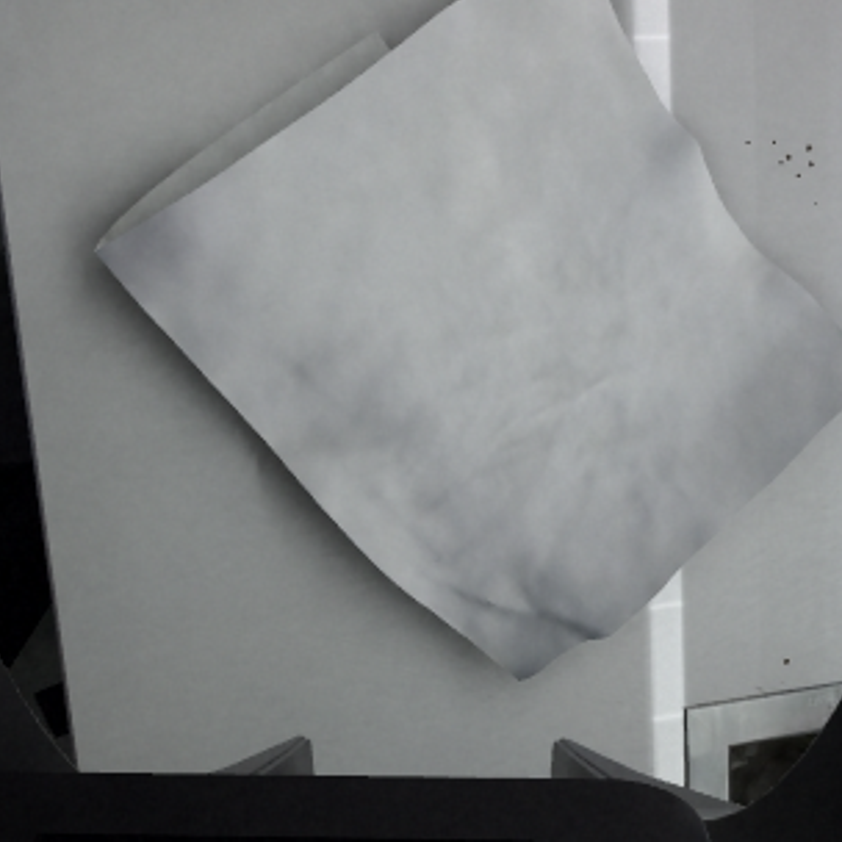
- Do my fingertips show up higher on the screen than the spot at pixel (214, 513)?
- no
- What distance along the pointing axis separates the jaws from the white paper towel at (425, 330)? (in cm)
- 12.0 cm
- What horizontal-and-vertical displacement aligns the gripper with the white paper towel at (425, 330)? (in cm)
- 0.3 cm to the left, 3.7 cm up
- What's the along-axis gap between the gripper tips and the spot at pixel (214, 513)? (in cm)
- 10.2 cm
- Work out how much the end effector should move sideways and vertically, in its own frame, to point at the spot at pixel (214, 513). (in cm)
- 6.7 cm to the left, 1.7 cm down
